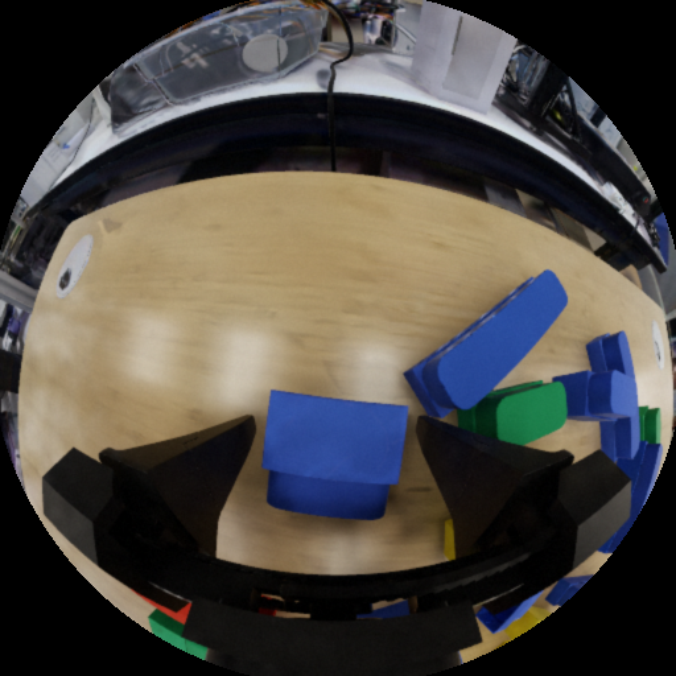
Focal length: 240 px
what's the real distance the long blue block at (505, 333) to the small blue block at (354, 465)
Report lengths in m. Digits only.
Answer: 0.098
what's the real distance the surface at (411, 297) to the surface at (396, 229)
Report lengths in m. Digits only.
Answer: 0.057
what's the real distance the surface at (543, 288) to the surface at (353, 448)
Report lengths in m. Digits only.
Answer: 0.146
